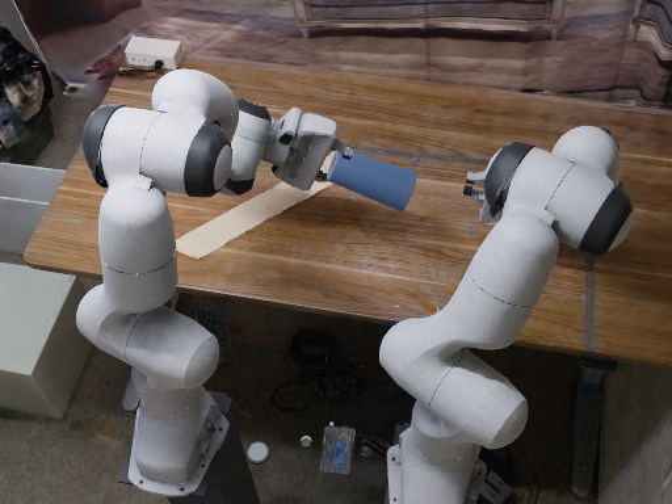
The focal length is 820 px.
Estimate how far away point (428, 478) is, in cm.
143.2
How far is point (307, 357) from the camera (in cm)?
263.7
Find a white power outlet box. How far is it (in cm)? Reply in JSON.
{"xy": [163, 57], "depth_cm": 217.8}
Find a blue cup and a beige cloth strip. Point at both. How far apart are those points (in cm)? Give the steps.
Blue cup: at (365, 172), depth ≈ 165.5 cm
Beige cloth strip: at (198, 239), depth ≈ 187.6 cm
Offset in the image plane ≈ 39.5 cm
Depth offset = 187.6 − 165.5 = 22.1 cm
Distance = √(offset in the image plane² + depth offset²) = √(39.5² + 22.1²) = 45.3 cm
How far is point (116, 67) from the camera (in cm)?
233.8
